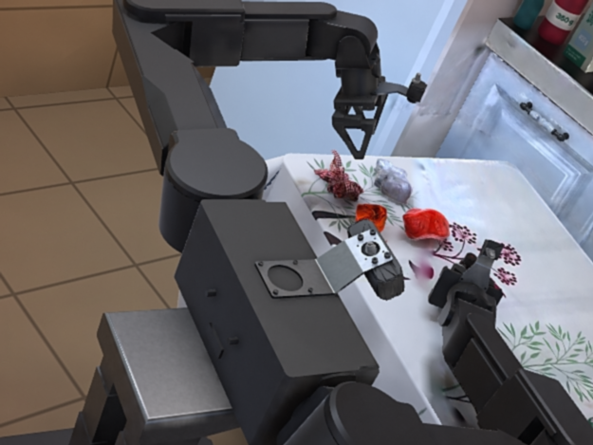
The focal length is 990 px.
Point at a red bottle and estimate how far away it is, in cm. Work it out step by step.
Pixel: (565, 16)
Opposite edges: (548, 9), (574, 24)
Apparent size = √((574 - 548)² + (24 - 9)²) = 30 px
Physical size ≈ 6.3 cm
Distance from the camera = focal length × physical size / apparent size = 990 × 6.3 / 30 = 207.9 cm
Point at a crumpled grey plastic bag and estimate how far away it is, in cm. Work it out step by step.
Pixel: (390, 175)
Opposite edges: (385, 195), (399, 168)
Apparent size = √((399 - 385)² + (195 - 168)²) = 30 px
Physical size ≈ 5.7 cm
Distance from the camera = focal length × physical size / apparent size = 990 × 5.7 / 30 = 188.1 cm
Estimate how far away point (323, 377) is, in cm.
98.1
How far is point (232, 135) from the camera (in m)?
1.216
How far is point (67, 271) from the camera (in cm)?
219.3
